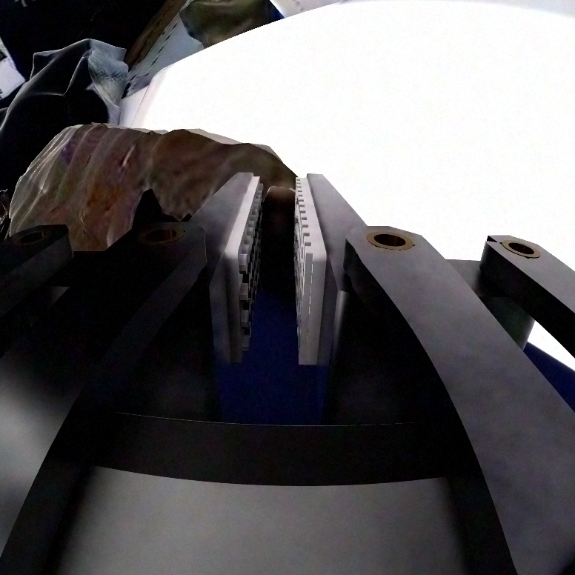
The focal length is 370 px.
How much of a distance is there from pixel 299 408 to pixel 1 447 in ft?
0.479

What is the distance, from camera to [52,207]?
254mm

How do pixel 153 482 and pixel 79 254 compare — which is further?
pixel 79 254

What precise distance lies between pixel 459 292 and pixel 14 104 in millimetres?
1000

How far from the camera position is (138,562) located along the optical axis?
1.5 cm

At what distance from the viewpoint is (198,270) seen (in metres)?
0.044

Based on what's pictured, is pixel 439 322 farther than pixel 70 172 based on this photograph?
No

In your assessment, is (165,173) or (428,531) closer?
(428,531)

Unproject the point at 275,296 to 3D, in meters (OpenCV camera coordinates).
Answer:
(-0.006, 0.004, 0.175)

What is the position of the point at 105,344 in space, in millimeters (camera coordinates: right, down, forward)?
(-13, 4, 25)

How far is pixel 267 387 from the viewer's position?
165 mm

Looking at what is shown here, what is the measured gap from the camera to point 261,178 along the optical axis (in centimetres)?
11.4

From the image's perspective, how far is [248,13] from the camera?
134.7cm

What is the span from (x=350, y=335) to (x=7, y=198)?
0.737m

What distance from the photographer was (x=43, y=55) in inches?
30.56

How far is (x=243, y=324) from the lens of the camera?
0.061 meters

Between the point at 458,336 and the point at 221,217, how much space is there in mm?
48

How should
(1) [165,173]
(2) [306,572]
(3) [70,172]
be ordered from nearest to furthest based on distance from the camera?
1. (2) [306,572]
2. (1) [165,173]
3. (3) [70,172]

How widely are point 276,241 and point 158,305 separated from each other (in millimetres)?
67

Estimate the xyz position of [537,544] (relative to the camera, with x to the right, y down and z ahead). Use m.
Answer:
(0.012, 0.012, 0.012)

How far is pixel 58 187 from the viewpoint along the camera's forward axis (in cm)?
26.5

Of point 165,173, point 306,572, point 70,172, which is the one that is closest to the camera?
point 306,572

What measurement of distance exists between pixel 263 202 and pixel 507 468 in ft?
0.313
